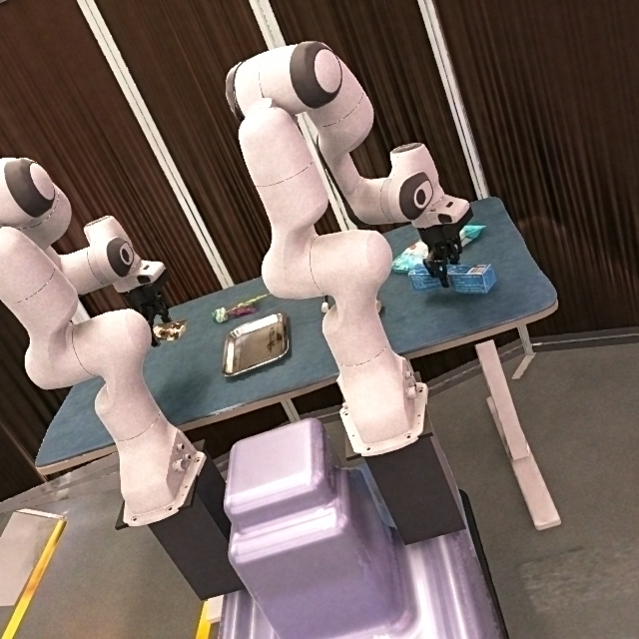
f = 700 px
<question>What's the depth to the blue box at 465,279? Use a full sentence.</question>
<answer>From where the picture was taken, the blue box at 465,279 is about 5.2 feet away.</answer>
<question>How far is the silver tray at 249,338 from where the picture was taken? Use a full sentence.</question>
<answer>From the lens, the silver tray at 249,338 is about 6.3 feet away.</answer>
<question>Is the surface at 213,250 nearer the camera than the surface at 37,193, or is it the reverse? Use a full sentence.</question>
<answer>Measured from the camera, the closer of the surface at 213,250 and the surface at 37,193 is the surface at 37,193.</answer>
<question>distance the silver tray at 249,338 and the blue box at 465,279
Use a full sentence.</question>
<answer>The vector from the silver tray at 249,338 to the blue box at 465,279 has a length of 2.1 feet.</answer>
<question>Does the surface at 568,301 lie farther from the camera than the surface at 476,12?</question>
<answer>Yes.</answer>
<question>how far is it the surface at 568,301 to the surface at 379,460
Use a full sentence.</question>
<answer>From the surface at 568,301 to the surface at 379,460 it is 4.2 feet.</answer>
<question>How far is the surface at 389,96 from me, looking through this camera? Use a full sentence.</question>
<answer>The surface at 389,96 has a depth from the camera of 6.9 feet.</answer>
